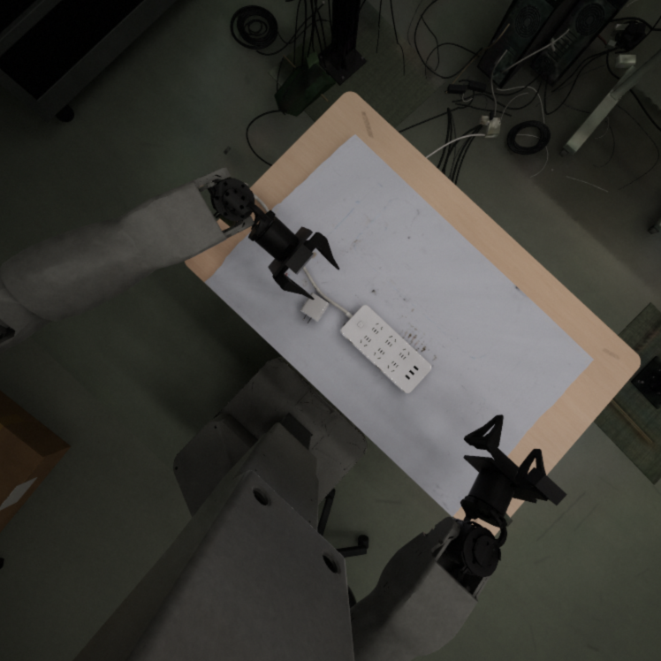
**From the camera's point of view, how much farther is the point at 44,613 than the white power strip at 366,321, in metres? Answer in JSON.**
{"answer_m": 0.60}

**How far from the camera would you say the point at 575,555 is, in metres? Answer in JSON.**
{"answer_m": 1.34}

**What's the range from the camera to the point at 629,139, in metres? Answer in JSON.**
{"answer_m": 1.46}

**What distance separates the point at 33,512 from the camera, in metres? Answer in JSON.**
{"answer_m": 1.30}

